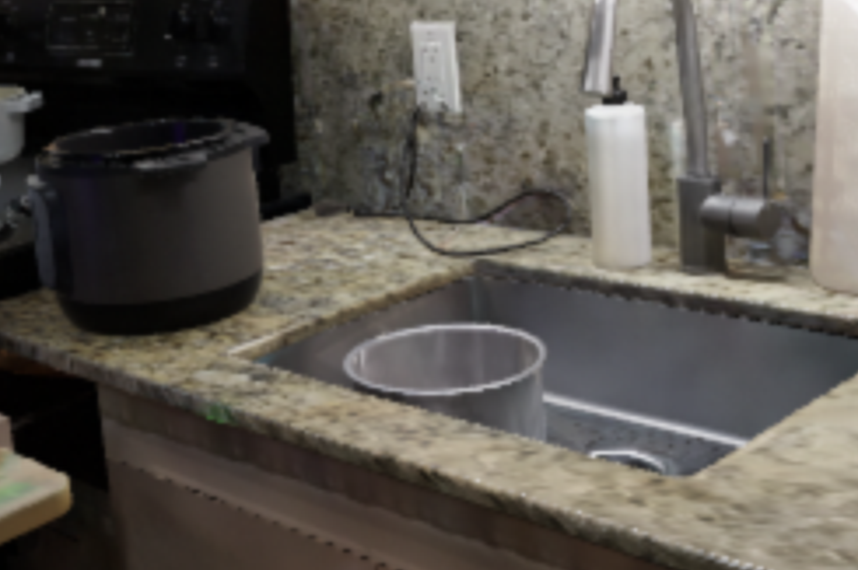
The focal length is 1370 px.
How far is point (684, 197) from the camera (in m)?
1.447
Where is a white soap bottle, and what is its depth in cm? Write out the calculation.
Location: (621, 159)
Opposite edges: (614, 105), (623, 272)
Apparent size = √((623 − 614)² + (272 − 105)²) = 167 px
Actual size ≈ 18.3 cm
Depth = focal length × actual size / apparent size = 1370 × 18.3 / 167 = 150.1 cm
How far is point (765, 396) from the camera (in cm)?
136.1
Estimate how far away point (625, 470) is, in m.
1.001
